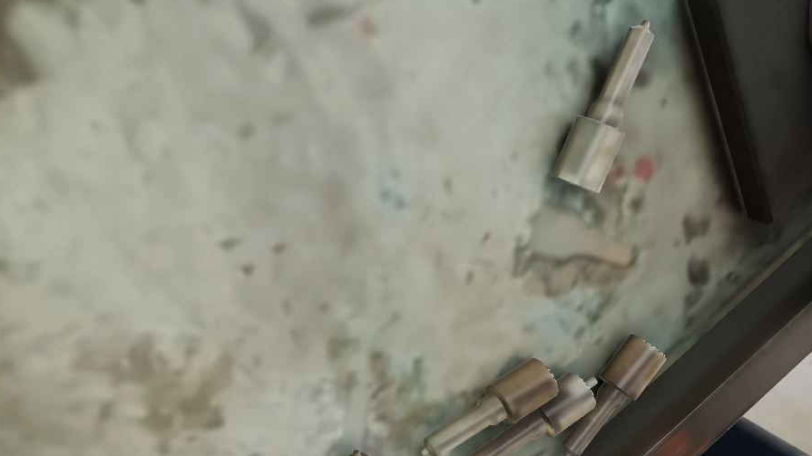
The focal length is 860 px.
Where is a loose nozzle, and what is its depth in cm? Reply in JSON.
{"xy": [601, 122], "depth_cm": 22.5}
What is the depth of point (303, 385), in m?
0.231
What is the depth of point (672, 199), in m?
0.267
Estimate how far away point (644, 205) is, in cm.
26.2
